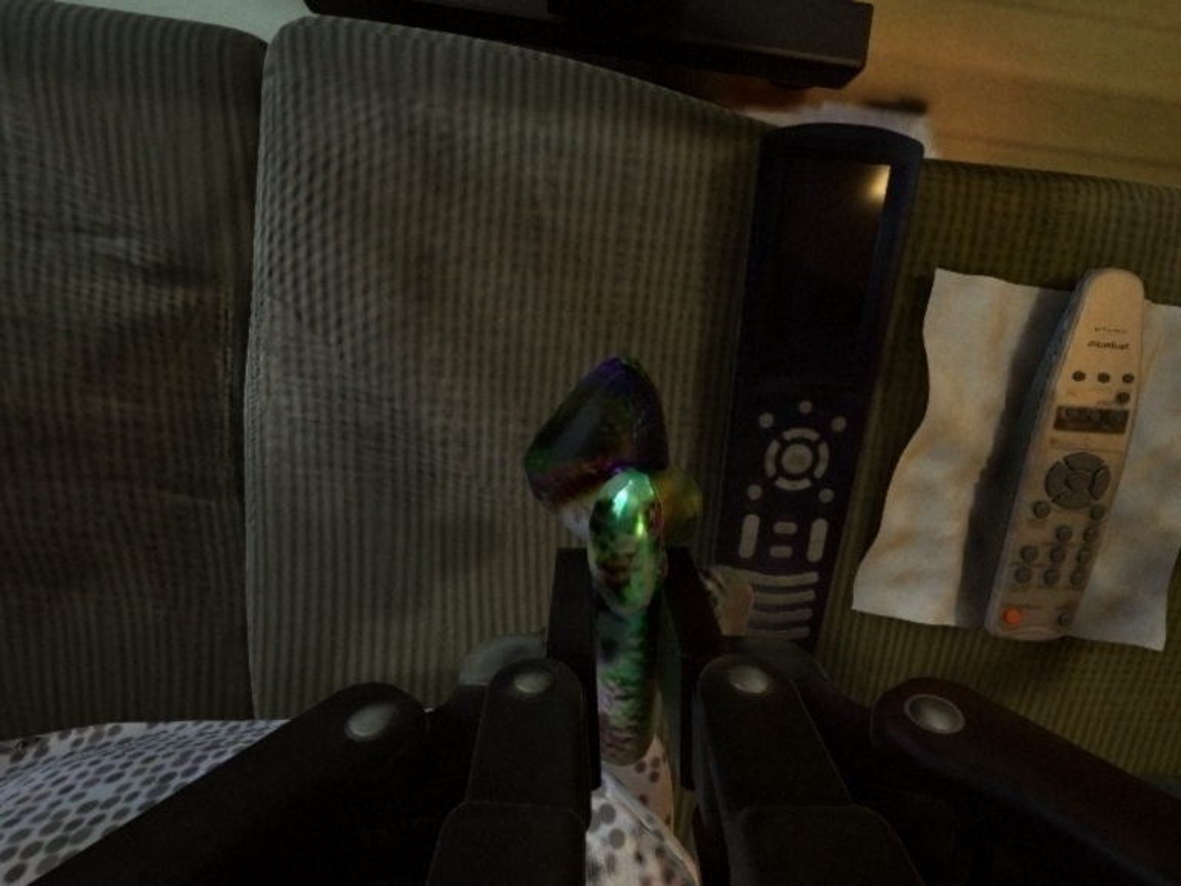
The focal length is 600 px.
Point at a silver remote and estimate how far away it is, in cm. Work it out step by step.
Location: (1064, 485)
Opposite edges: (1014, 639), (1120, 269)
Size in pixels = √((1120 - 1014)² + (639 - 269)²) = 385 px
True size ≈ 16.9 cm
Distance = focal length × true size / size in pixels = 600 × 16.9 / 385 = 26.3 cm
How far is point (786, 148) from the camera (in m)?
0.220
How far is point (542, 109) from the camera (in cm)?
23.6
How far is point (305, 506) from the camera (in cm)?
26.2
